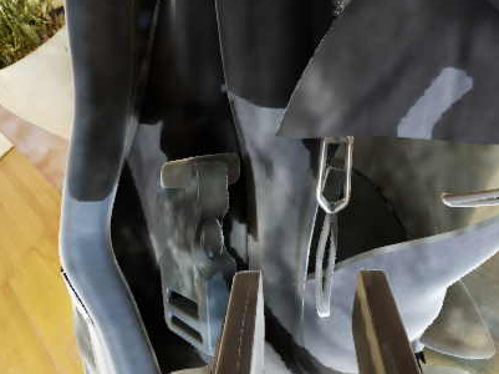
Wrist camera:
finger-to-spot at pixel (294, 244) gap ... 1.9 cm
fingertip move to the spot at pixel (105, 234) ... 5.6 cm to the left, 1.2 cm up, 1.1 cm forward
